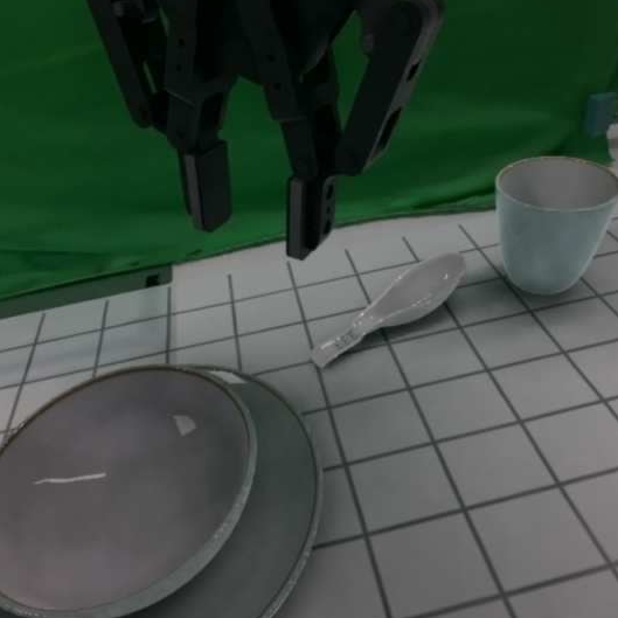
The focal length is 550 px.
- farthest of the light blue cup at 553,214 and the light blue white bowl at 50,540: the light blue cup
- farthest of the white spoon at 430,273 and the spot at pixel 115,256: the spot at pixel 115,256
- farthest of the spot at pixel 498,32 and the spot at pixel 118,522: the spot at pixel 498,32
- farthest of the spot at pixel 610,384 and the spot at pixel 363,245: the spot at pixel 363,245
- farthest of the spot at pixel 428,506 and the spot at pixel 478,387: the spot at pixel 478,387
